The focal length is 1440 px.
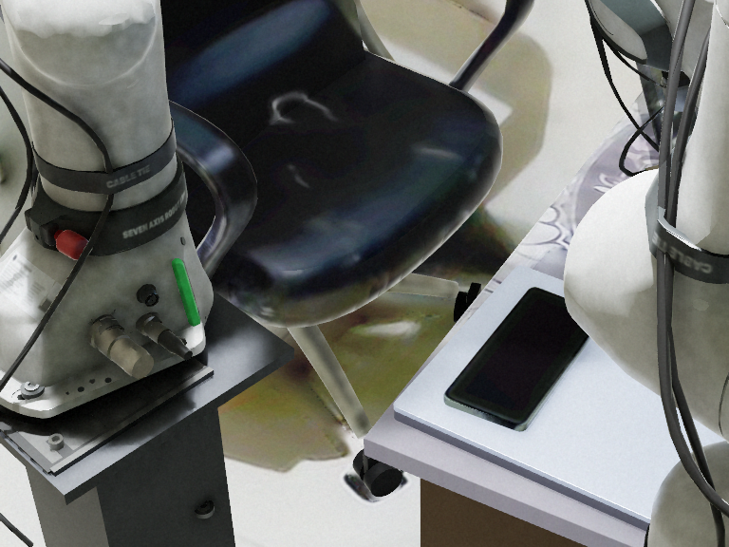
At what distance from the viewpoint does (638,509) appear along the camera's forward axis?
3.521 feet

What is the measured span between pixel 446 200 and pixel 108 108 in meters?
0.856

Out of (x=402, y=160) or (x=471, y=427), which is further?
(x=402, y=160)

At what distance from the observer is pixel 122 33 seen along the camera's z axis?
959 mm

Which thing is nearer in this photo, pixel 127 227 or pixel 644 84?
pixel 127 227

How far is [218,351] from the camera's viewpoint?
124.1 centimetres

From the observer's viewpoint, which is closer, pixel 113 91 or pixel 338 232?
pixel 113 91

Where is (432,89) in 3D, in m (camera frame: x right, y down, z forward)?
(0.097, -0.262, 2.052)

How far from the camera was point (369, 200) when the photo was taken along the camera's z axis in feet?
6.059

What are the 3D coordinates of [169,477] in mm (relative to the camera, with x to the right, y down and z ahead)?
(-174, 182, 1283)

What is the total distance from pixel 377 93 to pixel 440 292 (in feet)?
1.076

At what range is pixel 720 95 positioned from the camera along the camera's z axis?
23.00 inches

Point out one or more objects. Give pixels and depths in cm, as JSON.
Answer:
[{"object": "black smartphone", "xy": [492, 384], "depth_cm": 117.1}]

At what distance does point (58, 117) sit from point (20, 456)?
28.2 centimetres

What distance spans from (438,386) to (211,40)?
0.874m

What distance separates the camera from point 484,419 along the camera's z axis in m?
1.150

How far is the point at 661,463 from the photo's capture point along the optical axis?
110.8 centimetres

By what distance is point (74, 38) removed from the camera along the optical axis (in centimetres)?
94.9
